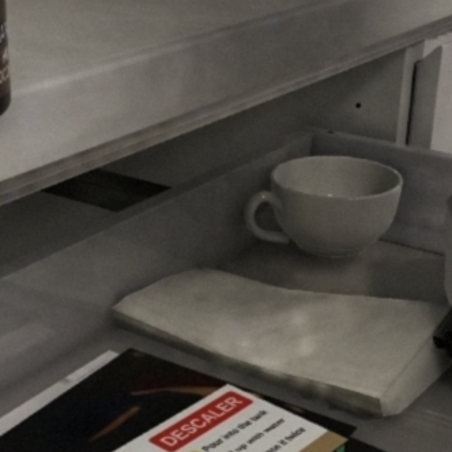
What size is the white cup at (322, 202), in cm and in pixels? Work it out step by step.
True size ≈ 9.2 cm
Edges: (271, 190), (392, 220)
Size in the image = √((392 - 271)² + (220 - 190)²) = 125 px
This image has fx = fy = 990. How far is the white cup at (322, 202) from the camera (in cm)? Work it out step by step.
Distance from the camera = focal length × true size / size in the image = 990 × 9.2 / 125 = 72.9 cm
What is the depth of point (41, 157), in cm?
42.1
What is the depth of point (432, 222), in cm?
75.3
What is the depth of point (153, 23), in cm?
51.7
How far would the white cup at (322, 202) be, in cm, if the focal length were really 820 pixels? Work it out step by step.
Distance from the camera = focal length × true size / size in the image = 820 × 9.2 / 125 = 60.4 cm
